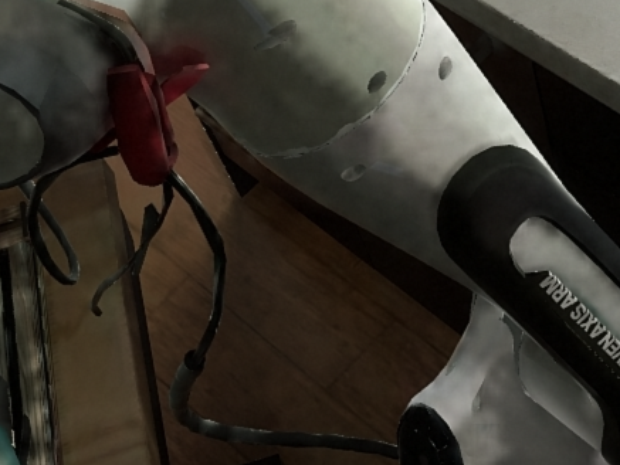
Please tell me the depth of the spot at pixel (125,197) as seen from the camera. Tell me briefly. About 2.24m.
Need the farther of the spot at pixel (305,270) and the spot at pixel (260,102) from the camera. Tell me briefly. Farther: the spot at pixel (305,270)
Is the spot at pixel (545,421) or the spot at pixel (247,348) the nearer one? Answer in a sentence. It looks like the spot at pixel (545,421) is nearer.
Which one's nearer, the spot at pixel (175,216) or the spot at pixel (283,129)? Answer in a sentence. The nearer one is the spot at pixel (283,129).
